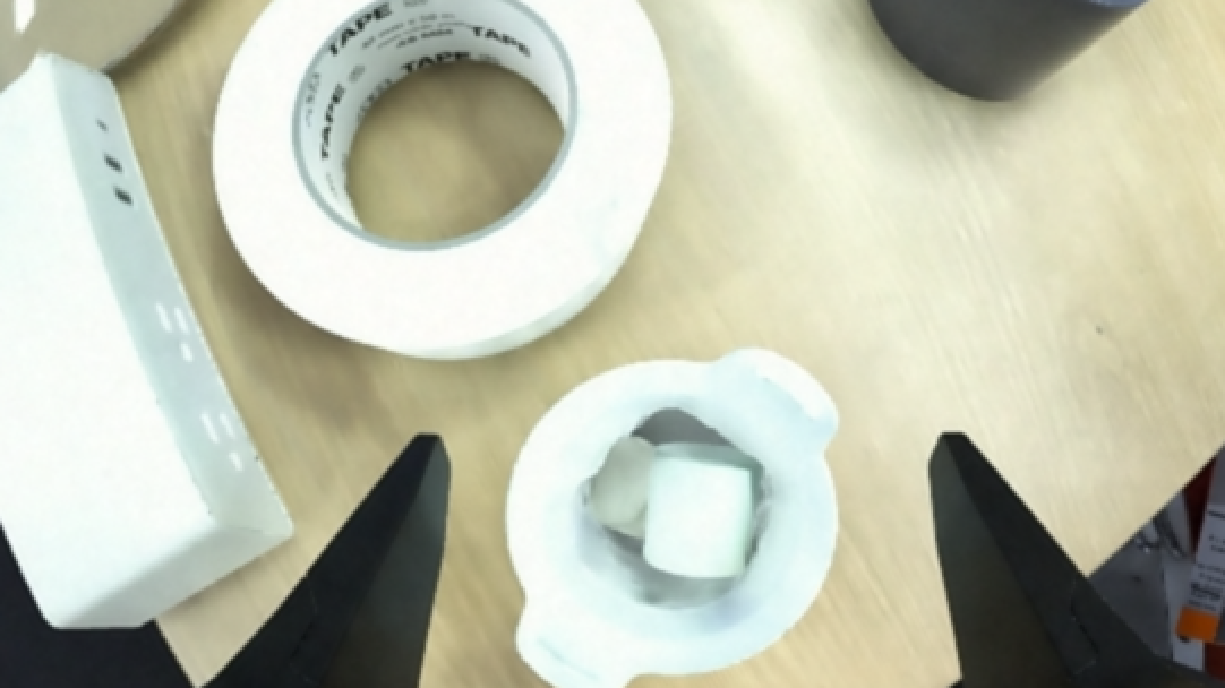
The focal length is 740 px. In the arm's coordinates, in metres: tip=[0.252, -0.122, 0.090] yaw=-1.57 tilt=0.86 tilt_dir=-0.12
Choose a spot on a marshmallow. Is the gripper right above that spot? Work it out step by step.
Marshmallow: pixel (725, 480)
Going straight down, the gripper lands at: (637, 429)
Error right in the image ≈ 0.016 m
Error up in the image ≈ -0.011 m
Image right, in the arm's axes = (cos(yaw), sin(yaw)) = (cos(-1.57), sin(-1.57)) = (0.001, -1.000)
Image up, in the arm's axes = (-sin(yaw), cos(yaw)) = (1.000, 0.001)
Move = error right × image right + error up × image up = 0.016 × (0.001, -1.000) + (-0.011) × (1.000, 0.001) = (-0.011, -0.016) m
Target = tip + move = (0.252, -0.122) + (-0.011, -0.016) = (0.241, -0.138) m
Length of the move = √((-0.011)² + (-0.016)²) = 0.019 m
Lined up (within 0.02 m)? 0.019 < 0.02, so yes
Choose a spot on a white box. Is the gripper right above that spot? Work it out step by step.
White box: pixel (96, 281)
Going straight down, the gripper lands at: (637, 429)
Error right in the image ≈ -0.160 m
Error up in the image ≈ 0.039 m
Image right, in the arm's axes = (cos(yaw), sin(yaw)) = (cos(-1.57), sin(-1.57)) = (0.001, -1.000)
Image up, in the arm's axes = (-sin(yaw), cos(yaw)) = (1.000, 0.001)
Move = error right × image right + error up × image up = -0.160 × (0.001, -1.000) + 0.039 × (1.000, 0.001) = (0.039, 0.160) m
Target = tip + move = (0.252, -0.122) + (0.039, 0.160) = (0.291, 0.038) m
Length of the move = √(0.039² + 0.160²) = 0.165 m
Lined up (within 0.02 m)? 0.165 ≥ 0.02, so no
